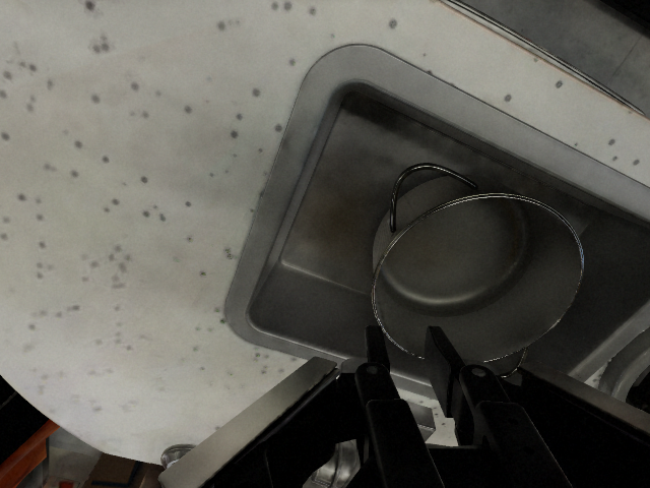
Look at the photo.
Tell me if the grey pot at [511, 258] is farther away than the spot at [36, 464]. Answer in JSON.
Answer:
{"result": false}
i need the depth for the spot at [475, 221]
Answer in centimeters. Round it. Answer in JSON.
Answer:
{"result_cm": 25}
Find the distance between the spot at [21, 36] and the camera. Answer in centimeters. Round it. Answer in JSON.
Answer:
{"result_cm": 15}
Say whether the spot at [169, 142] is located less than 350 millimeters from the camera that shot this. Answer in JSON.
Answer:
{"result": true}
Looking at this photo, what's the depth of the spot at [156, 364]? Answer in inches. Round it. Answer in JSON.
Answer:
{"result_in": 10}
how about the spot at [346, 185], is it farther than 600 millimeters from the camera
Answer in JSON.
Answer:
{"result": false}
